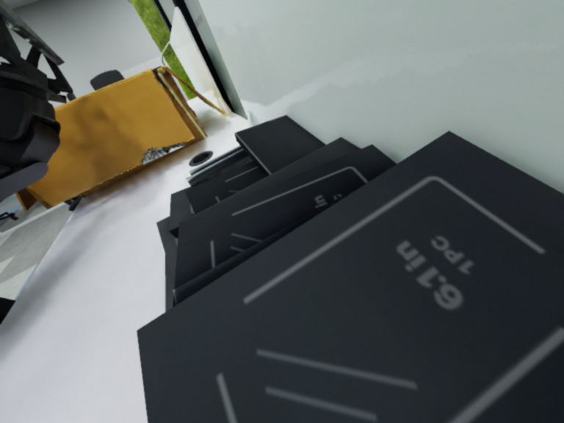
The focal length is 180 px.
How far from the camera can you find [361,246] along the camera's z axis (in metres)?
0.08

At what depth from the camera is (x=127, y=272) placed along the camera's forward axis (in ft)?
0.91

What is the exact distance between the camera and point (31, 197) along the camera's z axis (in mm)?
533

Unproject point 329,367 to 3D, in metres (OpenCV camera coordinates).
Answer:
(0.017, 0.054, 0.061)

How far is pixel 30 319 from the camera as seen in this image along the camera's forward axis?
268 mm

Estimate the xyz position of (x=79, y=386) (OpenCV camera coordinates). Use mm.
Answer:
(-211, 183, 183)

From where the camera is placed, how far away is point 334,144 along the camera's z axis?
19.7 centimetres

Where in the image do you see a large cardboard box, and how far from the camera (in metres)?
(89, 152), 0.449 metres

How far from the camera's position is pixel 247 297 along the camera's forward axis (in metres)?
0.08

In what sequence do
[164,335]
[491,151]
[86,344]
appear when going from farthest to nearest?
[86,344] > [491,151] > [164,335]

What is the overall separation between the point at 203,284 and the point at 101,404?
20.5 cm

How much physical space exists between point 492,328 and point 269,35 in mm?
311

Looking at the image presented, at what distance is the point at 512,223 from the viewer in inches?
2.80

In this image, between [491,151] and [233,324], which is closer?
[233,324]

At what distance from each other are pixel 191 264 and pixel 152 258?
0.21m

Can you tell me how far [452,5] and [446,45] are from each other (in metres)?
0.01

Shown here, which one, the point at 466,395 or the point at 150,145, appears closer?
the point at 466,395

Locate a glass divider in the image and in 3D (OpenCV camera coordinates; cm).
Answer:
(181, 26), at (-31.2, -57.7, 54.7)

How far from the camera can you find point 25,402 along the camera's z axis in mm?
188
